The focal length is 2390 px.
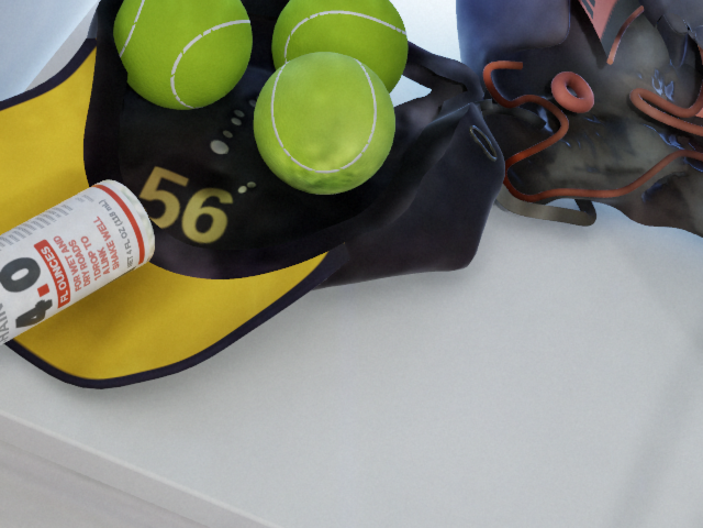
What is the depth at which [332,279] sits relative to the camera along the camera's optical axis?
1.055 metres

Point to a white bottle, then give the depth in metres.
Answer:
(42, 276), 1.000 metres

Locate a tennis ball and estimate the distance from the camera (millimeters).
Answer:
(324, 100), 1062 millimeters

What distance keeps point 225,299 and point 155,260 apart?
4.4 cm

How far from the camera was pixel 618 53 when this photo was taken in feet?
3.785

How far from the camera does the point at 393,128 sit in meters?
1.086

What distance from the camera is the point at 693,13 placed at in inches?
45.28

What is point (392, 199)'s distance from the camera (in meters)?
1.069

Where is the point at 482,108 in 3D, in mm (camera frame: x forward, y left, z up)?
(1136, -62, 74)

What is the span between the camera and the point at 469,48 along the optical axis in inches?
46.59

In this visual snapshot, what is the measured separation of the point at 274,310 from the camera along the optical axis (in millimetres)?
1018

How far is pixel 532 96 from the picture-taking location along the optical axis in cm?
114.1

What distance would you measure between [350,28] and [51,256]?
19.7 cm

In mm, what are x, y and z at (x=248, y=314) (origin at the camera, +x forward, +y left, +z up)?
(1020, 44, -21)

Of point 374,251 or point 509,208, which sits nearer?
point 374,251

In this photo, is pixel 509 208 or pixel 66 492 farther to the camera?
pixel 509 208

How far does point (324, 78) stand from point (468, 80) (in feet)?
0.366

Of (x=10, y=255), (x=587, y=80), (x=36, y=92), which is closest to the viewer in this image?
(x=10, y=255)

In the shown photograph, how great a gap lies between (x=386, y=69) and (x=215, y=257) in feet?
0.438
